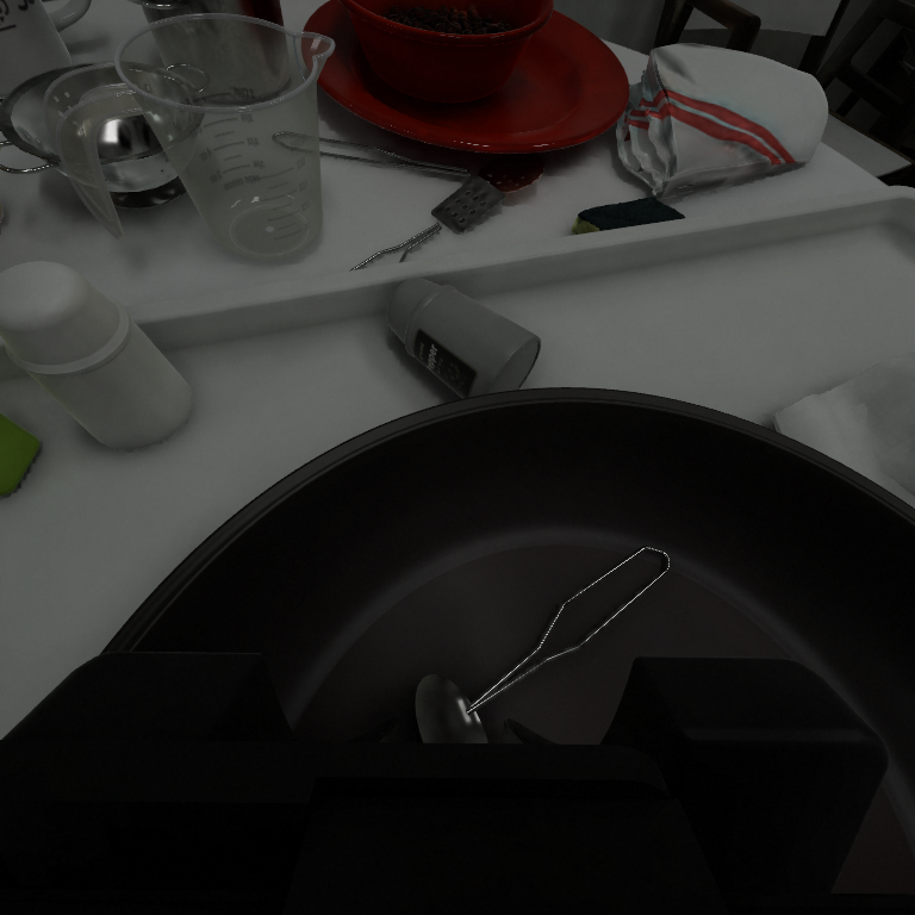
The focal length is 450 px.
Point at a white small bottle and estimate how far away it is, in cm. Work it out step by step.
Position in the image: (126, 408)
Opposite edges: (49, 394), (127, 311)
Size in pixels = sqrt((127 - 49)^2 + (394 - 311)^2) = 114 px
True size ≈ 4.1 cm
Depth = focal length * true size / size in pixels = 450 * 4.1 / 114 = 16.2 cm
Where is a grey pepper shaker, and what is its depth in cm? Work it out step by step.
Position in the image: (449, 347)
Opposite edges: (388, 302), (524, 381)
Size in pixels = sqrt((524 - 388)^2 + (381 - 302)^2) = 157 px
True size ≈ 7.6 cm
Depth = focal length * true size / size in pixels = 450 * 7.6 / 157 = 21.8 cm
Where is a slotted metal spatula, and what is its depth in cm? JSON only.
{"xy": [475, 184], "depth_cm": 30.3}
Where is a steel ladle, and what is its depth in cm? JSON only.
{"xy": [436, 696], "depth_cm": 15.8}
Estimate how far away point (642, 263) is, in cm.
27.7
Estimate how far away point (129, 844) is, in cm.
3.8
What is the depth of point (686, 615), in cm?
18.8
